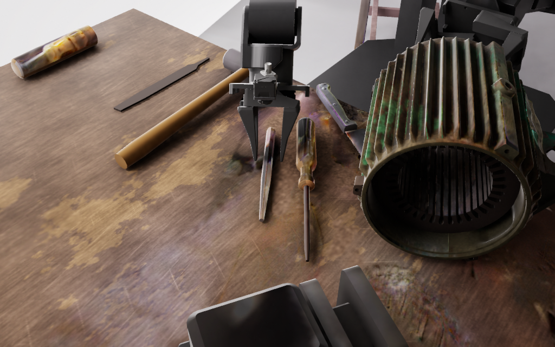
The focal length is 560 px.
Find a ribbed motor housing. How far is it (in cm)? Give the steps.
Pixel: (456, 162)
Edges: (445, 259), (473, 40)
Size in the image = √((473 − 445)² + (259 − 40)²) = 221 px
Physical size ≈ 25.9 cm
Distance = focal length × physical size ÷ size in the image = 560 × 25.9 ÷ 221 = 65.6 cm
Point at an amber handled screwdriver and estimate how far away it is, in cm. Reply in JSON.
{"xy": [303, 158], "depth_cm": 72.8}
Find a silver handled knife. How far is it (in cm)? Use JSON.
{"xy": [343, 121], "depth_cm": 80.6}
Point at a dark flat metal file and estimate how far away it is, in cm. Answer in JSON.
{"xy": [149, 92], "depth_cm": 87.6}
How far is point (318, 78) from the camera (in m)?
1.566
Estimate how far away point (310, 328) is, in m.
0.448
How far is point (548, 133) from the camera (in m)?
0.662
